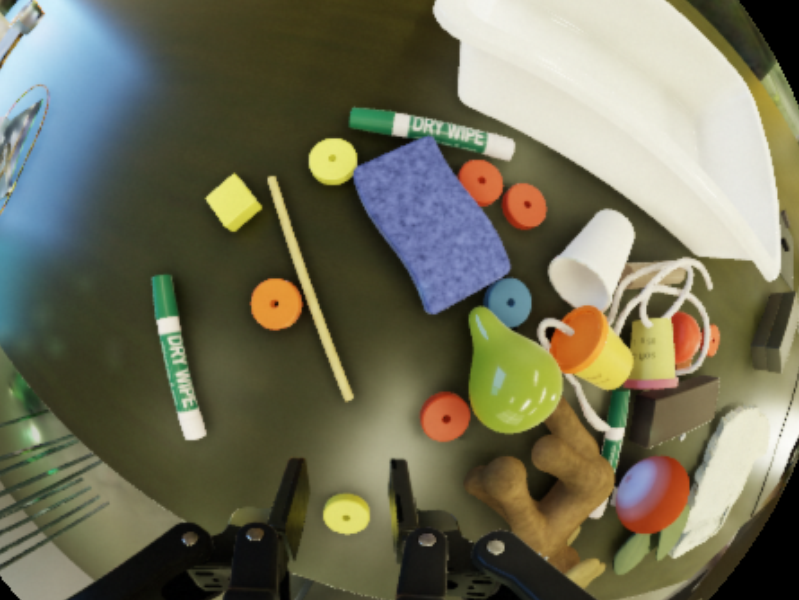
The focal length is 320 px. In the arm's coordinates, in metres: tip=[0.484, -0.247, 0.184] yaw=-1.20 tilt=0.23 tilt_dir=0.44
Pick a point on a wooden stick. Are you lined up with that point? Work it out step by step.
Wooden stick: pixel (318, 322)
Where the gripper would land: (357, 406)
Gap right in the image ≈ -0.025 m
Gap up in the image ≈ 0.059 m
Image right, in the arm's axes = (cos(yaw), sin(yaw)) = (cos(-1.20), sin(-1.20)) = (0.362, -0.932)
Image up, in the arm's axes = (-sin(yaw), cos(yaw)) = (0.932, 0.362)
Move = gap right × image right + gap up × image up = -0.025 × (0.362, -0.932) + 0.059 × (0.932, 0.362) = (0.046, 0.045) m
New position = tip + move = (0.484, -0.247) + (0.046, 0.045) = (0.530, -0.202) m
Distance to move = √(0.046² + 0.045²) = 0.064 m
Lined up (within 0.02 m)? 0.064 ≥ 0.02, so no
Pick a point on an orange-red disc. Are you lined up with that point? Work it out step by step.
Orange-red disc: pixel (483, 187)
Where the gripper would land: (357, 406)
Gap right in the image ≈ 0.089 m
Gap up in the image ≈ 0.151 m
Image right, in the arm's axes = (cos(yaw), sin(yaw)) = (cos(-1.20), sin(-1.20)) = (0.362, -0.932)
Image up, in the arm's axes = (-sin(yaw), cos(yaw)) = (0.932, 0.362)
Move = gap right × image right + gap up × image up = 0.089 × (0.362, -0.932) + 0.151 × (0.932, 0.362) = (0.173, -0.028) m
New position = tip + move = (0.484, -0.247) + (0.173, -0.028) = (0.657, -0.275) m
Distance to move = √(0.173² + (-0.028)²) = 0.175 m
Lined up (within 0.02 m)? 0.175 ≥ 0.02, so no
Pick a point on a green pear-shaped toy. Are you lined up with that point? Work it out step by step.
Green pear-shaped toy: pixel (505, 360)
Where the gripper would land: (357, 406)
Gap right in the image ≈ 0.084 m
Gap up in the image ≈ 0.037 m
Image right, in the arm's axes = (cos(yaw), sin(yaw)) = (cos(-1.20), sin(-1.20)) = (0.362, -0.932)
Image up, in the arm's axes = (-sin(yaw), cos(yaw)) = (0.932, 0.362)
Move = gap right × image right + gap up × image up = 0.084 × (0.362, -0.932) + 0.037 × (0.932, 0.362) = (0.065, -0.065) m
New position = tip + move = (0.484, -0.247) + (0.065, -0.065) = (0.549, -0.312) m
Distance to move = √(0.065² + (-0.065)²) = 0.092 m
Lined up (within 0.02 m)? 0.092 ≥ 0.02, so no
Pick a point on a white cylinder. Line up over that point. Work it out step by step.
White cylinder: pixel (602, 238)
Where the gripper would land: (357, 406)
Gap right in the image ≈ 0.167 m
Gap up in the image ≈ 0.111 m
Image right, in the arm's axes = (cos(yaw), sin(yaw)) = (cos(-1.20), sin(-1.20)) = (0.362, -0.932)
Image up, in the arm's axes = (-sin(yaw), cos(yaw)) = (0.932, 0.362)
Move = gap right × image right + gap up × image up = 0.167 × (0.362, -0.932) + 0.111 × (0.932, 0.362) = (0.164, -0.115) m
New position = tip + move = (0.484, -0.247) + (0.164, -0.115) = (0.648, -0.362) m
Distance to move = √(0.164² + (-0.115)²) = 0.200 m
Lined up before moving (within 0.02 m)? 0.200 ≥ 0.02, so no
